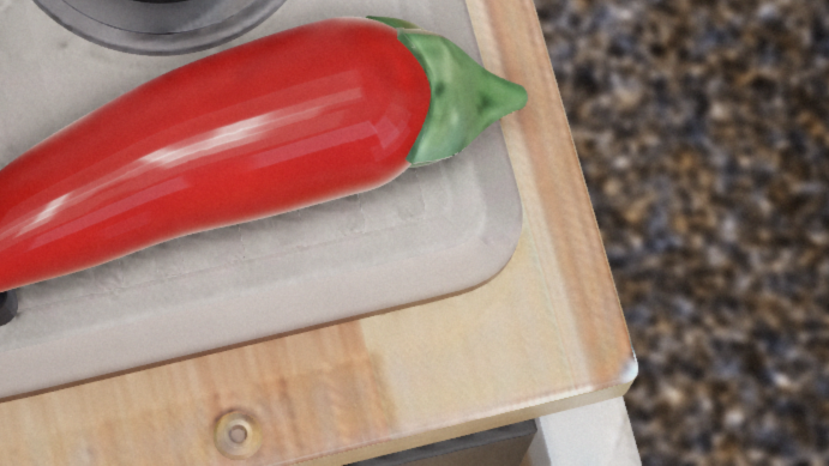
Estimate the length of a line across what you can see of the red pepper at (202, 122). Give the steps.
Physical span ≈ 2.4 cm
Edges: (186, 64), (231, 224)
Apparent span = √((231 - 186)² + (224 - 64)²) = 166 px
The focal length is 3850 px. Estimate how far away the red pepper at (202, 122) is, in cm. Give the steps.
Distance = focal length × physical span / apparent span = 3850 × 2.4 / 166 = 55.7 cm
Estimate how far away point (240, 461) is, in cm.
57.2
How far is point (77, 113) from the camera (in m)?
0.573
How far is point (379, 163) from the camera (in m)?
0.555
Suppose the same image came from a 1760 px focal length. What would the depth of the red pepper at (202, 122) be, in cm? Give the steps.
Distance = focal length × physical span / apparent span = 1760 × 2.4 / 166 = 25.4 cm
